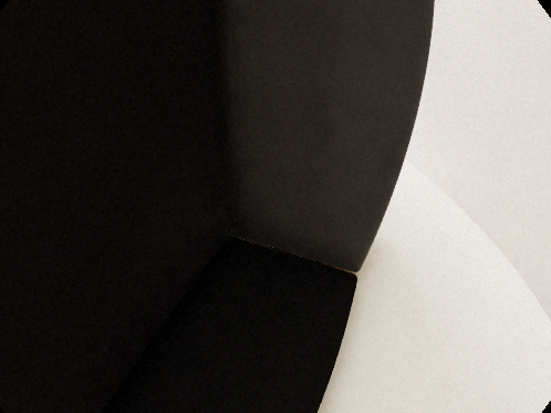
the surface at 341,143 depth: 3.4 inches
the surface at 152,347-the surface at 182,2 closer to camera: The surface at 182,2
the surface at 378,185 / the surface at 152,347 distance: 5.0 inches
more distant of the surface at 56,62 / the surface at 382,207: The surface at 382,207
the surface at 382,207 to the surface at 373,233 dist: 0.6 inches
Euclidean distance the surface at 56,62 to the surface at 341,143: 3.7 inches
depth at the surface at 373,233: 4.2 inches
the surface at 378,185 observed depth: 3.6 inches
